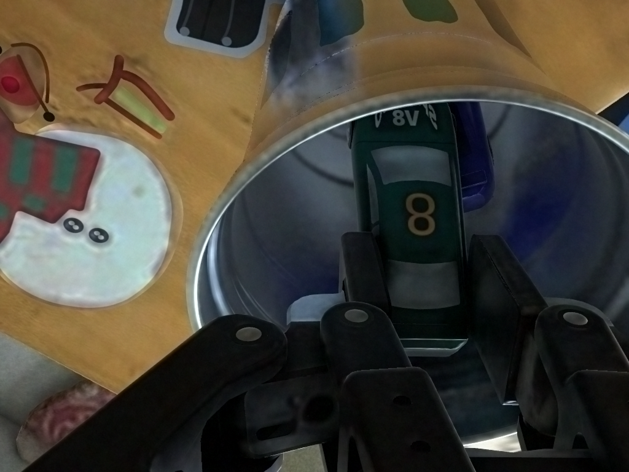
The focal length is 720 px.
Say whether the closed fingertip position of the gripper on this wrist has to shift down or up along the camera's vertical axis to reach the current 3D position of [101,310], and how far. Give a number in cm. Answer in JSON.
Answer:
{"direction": "down", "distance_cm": 2.3}

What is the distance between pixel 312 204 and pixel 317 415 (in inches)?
4.05

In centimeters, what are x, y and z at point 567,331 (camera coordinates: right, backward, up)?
(4.2, -12.0, -1.6)

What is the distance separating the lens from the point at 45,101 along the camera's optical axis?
24.9 cm

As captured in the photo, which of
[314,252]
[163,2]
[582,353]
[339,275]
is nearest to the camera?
[582,353]

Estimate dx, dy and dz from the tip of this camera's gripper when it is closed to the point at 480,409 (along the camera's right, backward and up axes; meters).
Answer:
(0.016, -0.004, -0.033)

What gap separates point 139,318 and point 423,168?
0.188 meters

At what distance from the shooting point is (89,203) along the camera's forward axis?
0.278 m

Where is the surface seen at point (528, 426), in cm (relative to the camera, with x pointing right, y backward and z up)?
(3.9, -13.2, -3.5)

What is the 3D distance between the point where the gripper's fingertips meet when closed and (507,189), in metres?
0.052

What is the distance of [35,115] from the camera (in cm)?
25.3

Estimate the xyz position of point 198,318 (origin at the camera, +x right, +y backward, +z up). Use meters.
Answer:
(-0.023, -0.142, -0.016)

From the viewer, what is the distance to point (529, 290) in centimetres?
13.9

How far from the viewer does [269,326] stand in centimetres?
11.9

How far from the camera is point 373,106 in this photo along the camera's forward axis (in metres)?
0.112

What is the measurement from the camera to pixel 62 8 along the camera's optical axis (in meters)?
0.229

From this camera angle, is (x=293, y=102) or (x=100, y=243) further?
(x=100, y=243)

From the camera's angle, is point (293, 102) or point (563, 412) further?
point (293, 102)

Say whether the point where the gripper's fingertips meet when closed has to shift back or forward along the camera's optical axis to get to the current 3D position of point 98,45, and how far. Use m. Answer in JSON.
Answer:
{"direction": "forward", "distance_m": 0.067}

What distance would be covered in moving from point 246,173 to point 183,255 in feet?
0.595

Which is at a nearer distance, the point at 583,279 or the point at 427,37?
the point at 427,37

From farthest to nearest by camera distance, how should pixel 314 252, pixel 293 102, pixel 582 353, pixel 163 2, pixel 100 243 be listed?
pixel 100 243 > pixel 163 2 > pixel 314 252 > pixel 293 102 > pixel 582 353

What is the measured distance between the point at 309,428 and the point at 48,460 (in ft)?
0.153

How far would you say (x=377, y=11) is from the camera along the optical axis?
15.9 cm

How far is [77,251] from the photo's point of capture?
11.54 inches

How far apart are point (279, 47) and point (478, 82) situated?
0.076m

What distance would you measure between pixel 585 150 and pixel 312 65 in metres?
0.064
